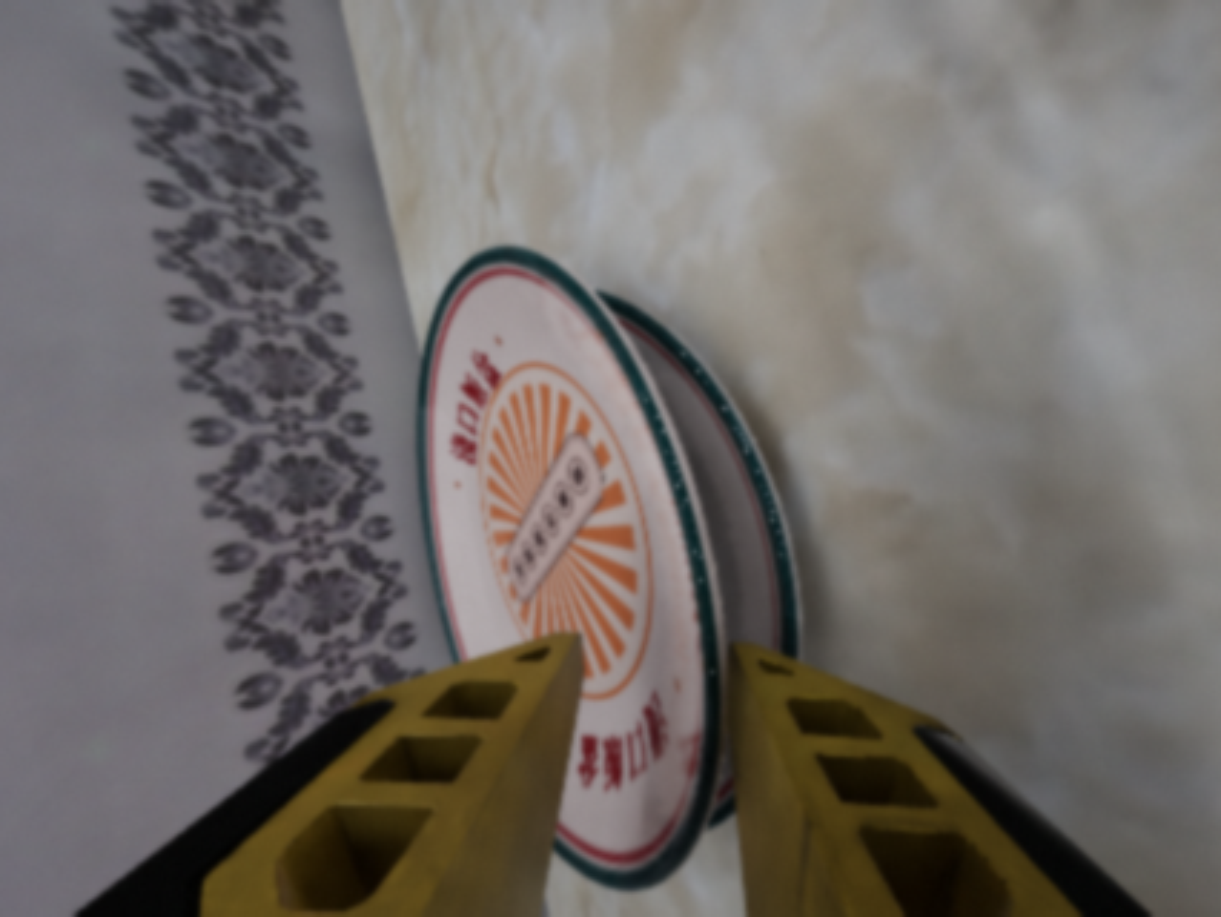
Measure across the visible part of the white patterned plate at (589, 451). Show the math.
True size ~ 17.2 cm
Edges: (492, 246), (652, 887)
Size in pixels = sqrt((652 - 492)**2 + (887 - 246)**2) = 661 px
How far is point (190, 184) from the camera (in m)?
0.21
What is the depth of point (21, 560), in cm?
15.4
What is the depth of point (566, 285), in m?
0.10
